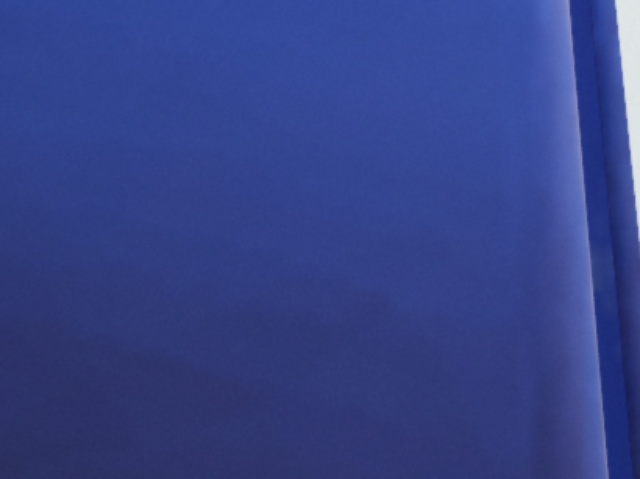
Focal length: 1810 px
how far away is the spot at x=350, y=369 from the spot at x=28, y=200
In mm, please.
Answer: approx. 16 mm
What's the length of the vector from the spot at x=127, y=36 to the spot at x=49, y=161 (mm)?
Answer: approx. 7 mm
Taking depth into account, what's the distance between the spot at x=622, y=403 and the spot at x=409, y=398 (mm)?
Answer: approx. 10 mm
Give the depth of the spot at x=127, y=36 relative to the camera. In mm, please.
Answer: approx. 81 mm
